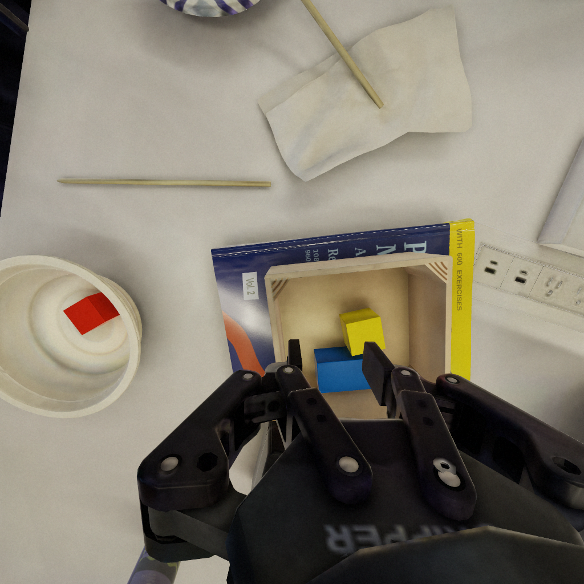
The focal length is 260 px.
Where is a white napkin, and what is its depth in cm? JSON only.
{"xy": [327, 114], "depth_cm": 24.1}
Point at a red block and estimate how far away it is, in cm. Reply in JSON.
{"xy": [92, 315], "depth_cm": 24.9}
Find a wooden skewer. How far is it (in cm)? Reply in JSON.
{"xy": [235, 183], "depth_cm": 25.7}
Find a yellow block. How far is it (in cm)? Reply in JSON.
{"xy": [355, 325], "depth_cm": 21.5}
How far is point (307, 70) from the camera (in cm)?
23.9
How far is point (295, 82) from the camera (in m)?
0.241
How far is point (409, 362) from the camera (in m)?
0.255
